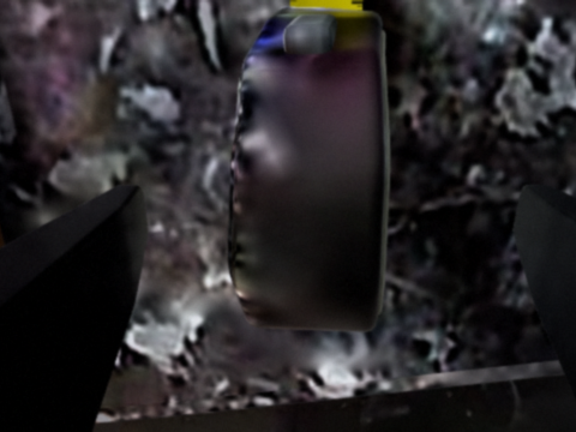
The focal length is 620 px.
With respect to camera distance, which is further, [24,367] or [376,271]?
[376,271]

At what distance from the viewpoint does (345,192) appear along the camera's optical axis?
0.384 ft

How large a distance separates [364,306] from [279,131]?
0.04m

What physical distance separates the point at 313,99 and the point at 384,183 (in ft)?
0.07

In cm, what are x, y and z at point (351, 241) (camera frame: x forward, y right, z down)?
(12.0, 1.2, 0.5)

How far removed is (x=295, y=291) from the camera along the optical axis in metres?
0.12

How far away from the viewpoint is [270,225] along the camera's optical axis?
0.392ft

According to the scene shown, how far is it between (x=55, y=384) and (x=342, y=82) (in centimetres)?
7.6

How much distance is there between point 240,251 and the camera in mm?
121

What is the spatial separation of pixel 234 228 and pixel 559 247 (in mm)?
58

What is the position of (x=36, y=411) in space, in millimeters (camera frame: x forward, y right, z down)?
(75, -30, 23)

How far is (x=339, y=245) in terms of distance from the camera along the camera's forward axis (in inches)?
4.72

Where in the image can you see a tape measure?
(287, 160)

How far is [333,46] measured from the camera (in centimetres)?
13.0

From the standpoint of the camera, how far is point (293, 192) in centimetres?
11.8

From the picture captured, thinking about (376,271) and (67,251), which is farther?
(376,271)

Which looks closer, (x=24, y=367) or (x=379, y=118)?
(x=24, y=367)

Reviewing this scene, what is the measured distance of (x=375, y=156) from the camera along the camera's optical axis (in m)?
0.12
